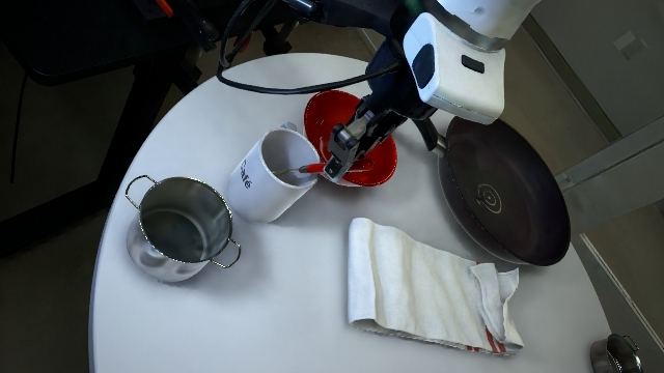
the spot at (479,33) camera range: 35.3 cm
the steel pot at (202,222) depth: 56.4 cm
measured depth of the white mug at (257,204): 57.9 cm
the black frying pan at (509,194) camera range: 96.1 cm
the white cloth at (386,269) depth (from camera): 65.4 cm
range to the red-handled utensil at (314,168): 54.6 cm
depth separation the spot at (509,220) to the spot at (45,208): 21.3 cm
